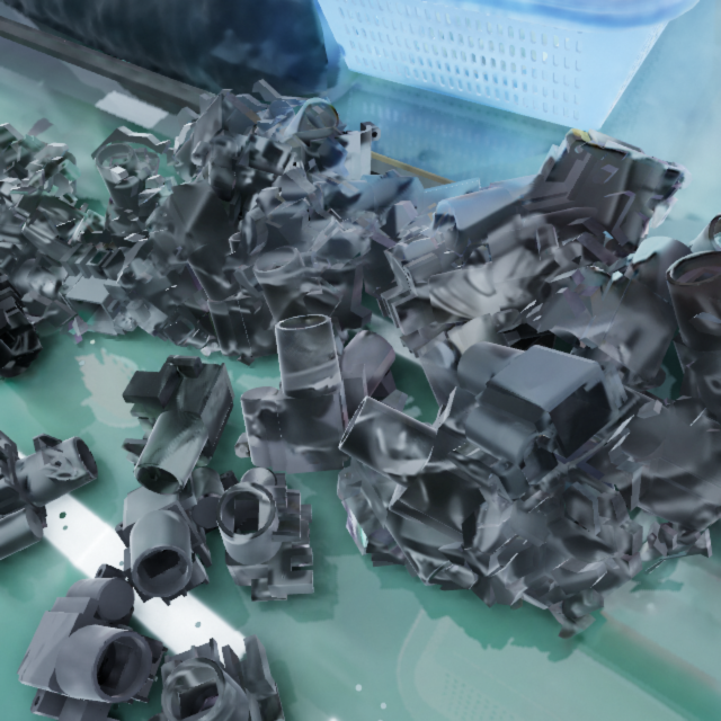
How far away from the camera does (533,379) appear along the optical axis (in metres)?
0.27

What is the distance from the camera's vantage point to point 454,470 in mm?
277

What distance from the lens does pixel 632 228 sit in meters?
0.35

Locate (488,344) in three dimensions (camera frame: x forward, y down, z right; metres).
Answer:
(0.310, -0.007, 0.058)

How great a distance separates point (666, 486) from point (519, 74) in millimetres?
310

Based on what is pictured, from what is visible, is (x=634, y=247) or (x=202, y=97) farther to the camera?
(x=202, y=97)

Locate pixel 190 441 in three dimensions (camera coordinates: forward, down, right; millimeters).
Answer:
(335, 40, -84)

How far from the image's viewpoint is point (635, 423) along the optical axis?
30.0 centimetres

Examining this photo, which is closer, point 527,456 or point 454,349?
point 527,456

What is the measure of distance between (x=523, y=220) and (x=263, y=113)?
0.24m

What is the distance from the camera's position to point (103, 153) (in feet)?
1.47

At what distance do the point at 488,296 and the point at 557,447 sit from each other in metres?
0.10

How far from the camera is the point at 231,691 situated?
0.867 ft

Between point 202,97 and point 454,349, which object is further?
point 202,97

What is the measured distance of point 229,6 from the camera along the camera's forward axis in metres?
0.53

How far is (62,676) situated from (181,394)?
0.447ft

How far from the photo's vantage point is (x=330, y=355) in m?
0.30

